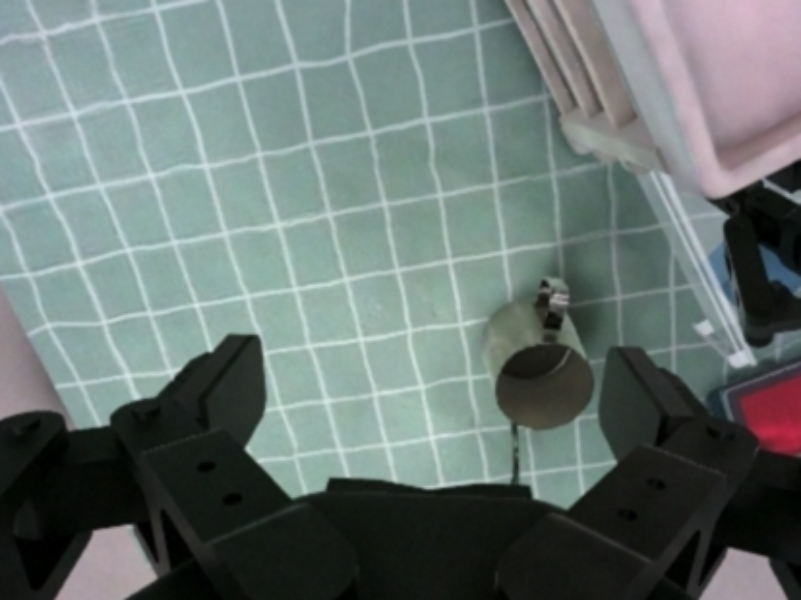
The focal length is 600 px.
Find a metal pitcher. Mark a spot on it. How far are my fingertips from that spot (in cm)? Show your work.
Where the fingertips would meet: at (432, 365), depth ≈ 15.6 cm
Metal pitcher: at (542, 335), depth ≈ 37.8 cm
Forward = object depth − fingertip depth = 37.8 − 15.6 = 22.2 cm
Right of the fingertips ≈ 7.4 cm
Down from the fingertips ≈ -1.8 cm
Straight-line distance = √(forward² + right² + down²) = √(22.2² + 7.4² + (-1.8)²) = 23.5 cm
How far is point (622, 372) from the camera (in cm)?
13.5
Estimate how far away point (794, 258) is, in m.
0.28
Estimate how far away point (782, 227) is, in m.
0.27
